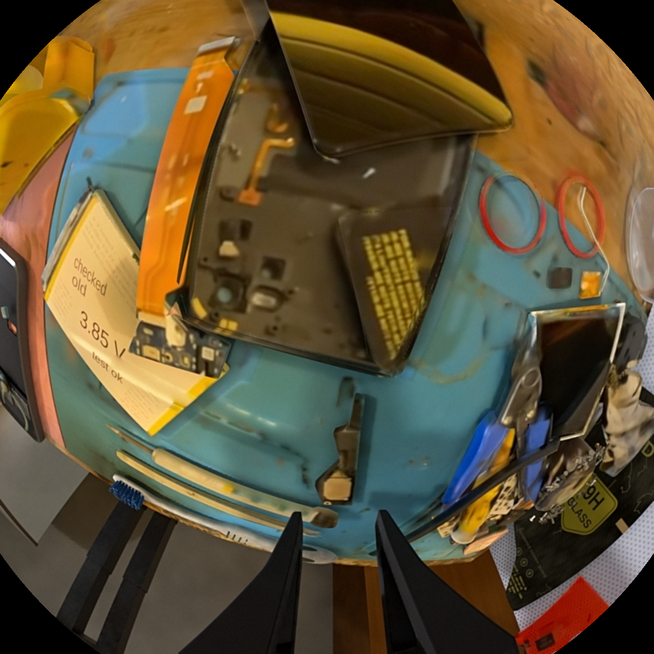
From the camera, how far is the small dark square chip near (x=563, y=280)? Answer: The range from the camera to the small dark square chip near (x=563, y=280) is 8.2cm.
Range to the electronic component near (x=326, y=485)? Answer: The scene depth at the electronic component near (x=326, y=485) is 11.2cm.
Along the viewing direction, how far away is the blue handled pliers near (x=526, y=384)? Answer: The blue handled pliers near (x=526, y=384) are at a depth of 8.8cm.
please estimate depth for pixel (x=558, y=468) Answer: Along the camera's viewing axis, pixel (x=558, y=468) is 9.2cm out.
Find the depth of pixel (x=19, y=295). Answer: The z-distance from the camera to pixel (x=19, y=295) is 8.0cm.
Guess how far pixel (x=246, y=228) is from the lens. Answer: Pixel (x=246, y=228) lies at roughly 7.7cm from the camera.
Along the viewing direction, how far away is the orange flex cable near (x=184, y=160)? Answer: The distance from the camera to the orange flex cable near (x=184, y=160) is 7.0cm.
